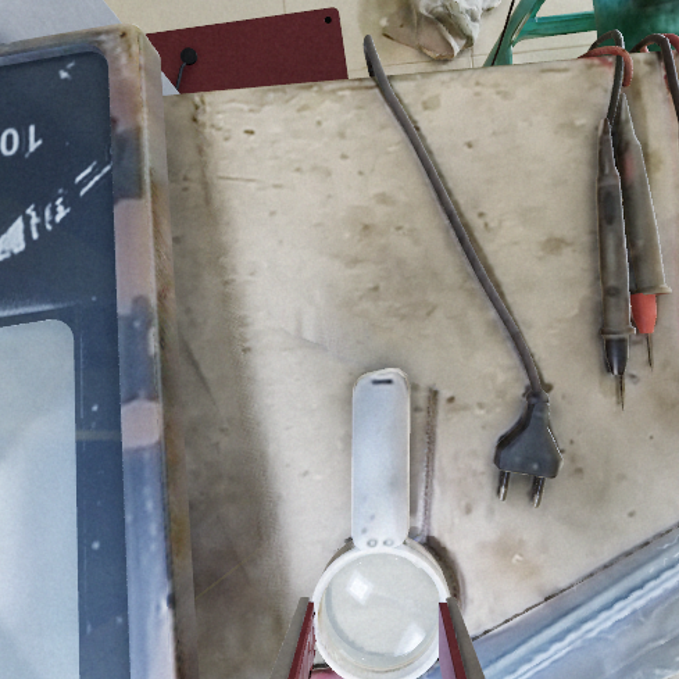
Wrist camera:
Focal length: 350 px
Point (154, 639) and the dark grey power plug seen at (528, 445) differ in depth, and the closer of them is point (154, 639).
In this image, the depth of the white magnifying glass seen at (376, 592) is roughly 7.1 in.
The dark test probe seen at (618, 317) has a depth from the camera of 6.6 in.
